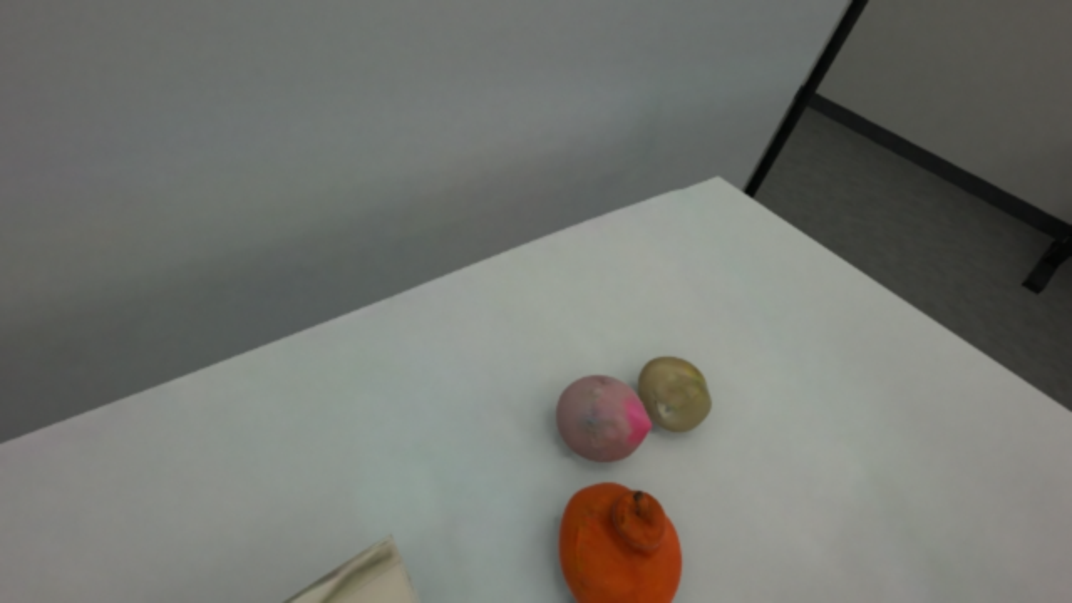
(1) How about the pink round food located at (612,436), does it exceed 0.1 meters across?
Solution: no
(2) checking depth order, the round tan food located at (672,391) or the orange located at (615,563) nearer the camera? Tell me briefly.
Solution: Looks like the orange.
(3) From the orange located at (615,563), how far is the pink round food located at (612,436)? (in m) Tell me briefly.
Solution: About 0.097 meters.
